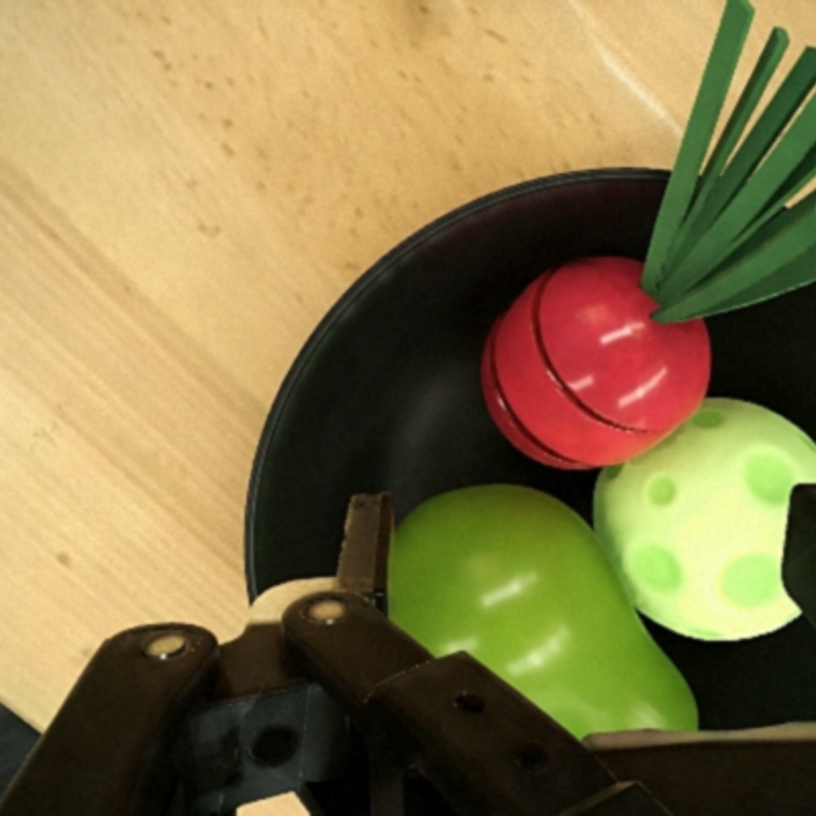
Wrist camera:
hand move to the red radish near x=704, y=266 (cm; positive means left and down and forward)	[-3, -4, 3]
fingertip-to-pixel x=649, y=154 lateral offset (cm; positive means left)	-4
camera range to pixel x=649, y=154 (cm)	24
pixel x=649, y=154 vertical offset from gripper line, gripper frame (cm; use signs: + is down)	-7
